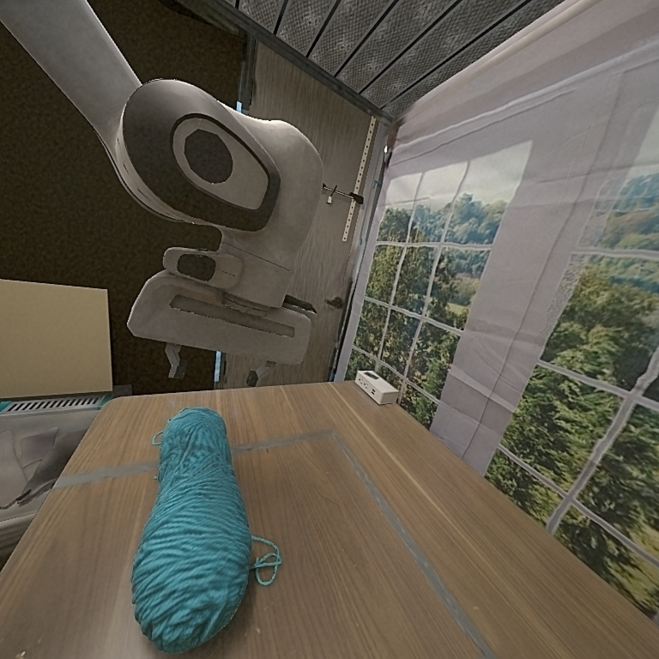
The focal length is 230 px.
Give the depth of the spot at pixel x=545, y=249 relative to the camera.
0.424 metres
The spot at pixel x=332, y=5: how much farther than the spot at pixel x=593, y=348?
0.714 metres
Which is at a greater distance from the camera, the white box at x=389, y=396 or the white slotted vent at x=46, y=409?
The white slotted vent
